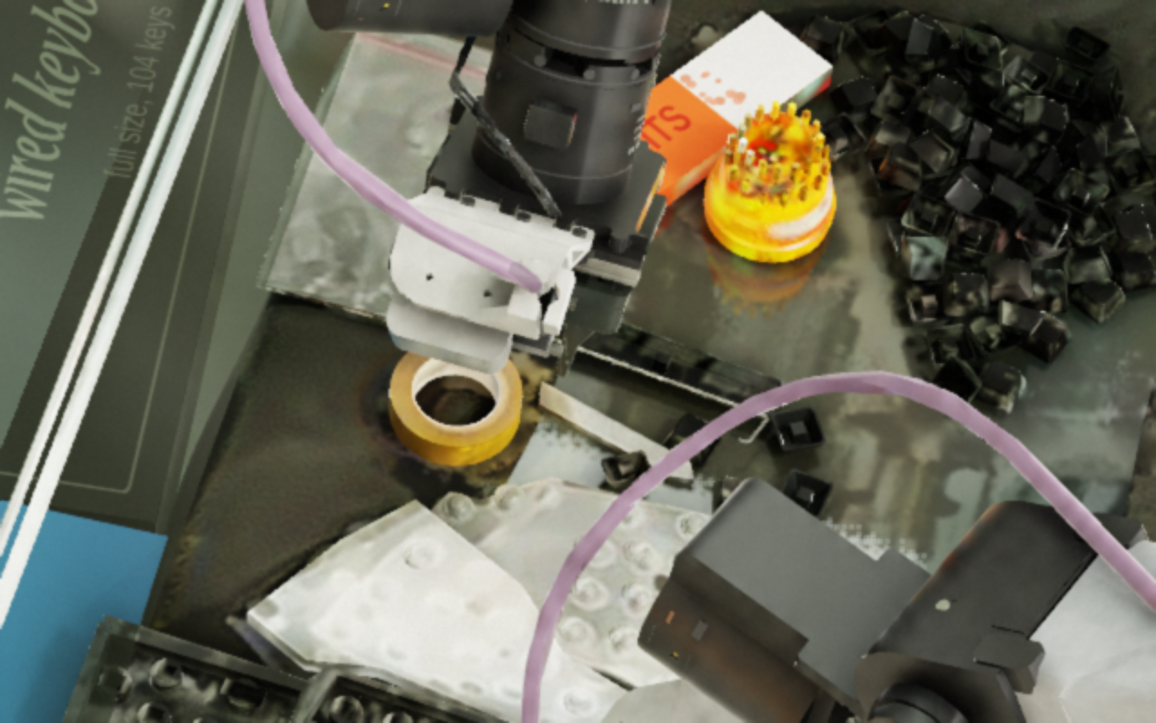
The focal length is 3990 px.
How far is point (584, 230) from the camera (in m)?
1.37
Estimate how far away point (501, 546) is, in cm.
150.7
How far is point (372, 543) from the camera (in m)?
1.50
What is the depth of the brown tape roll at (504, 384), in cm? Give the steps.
Actual size ~ 5.1 cm
Edge pixels: (388, 406), (520, 414)
Apparent size = sqrt((520 - 388)**2 + (414 - 406)**2) = 132 px
Depth = focal length * actual size / apparent size = 3990 * 5.1 / 132 = 154.2 cm
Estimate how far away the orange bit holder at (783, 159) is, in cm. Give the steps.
Actual size ~ 6.0 cm
Edge pixels: (770, 112), (770, 262)
Apparent size = 262 - 112 = 150 px
Depth = focal length * actual size / apparent size = 3990 * 6.0 / 150 = 159.6 cm
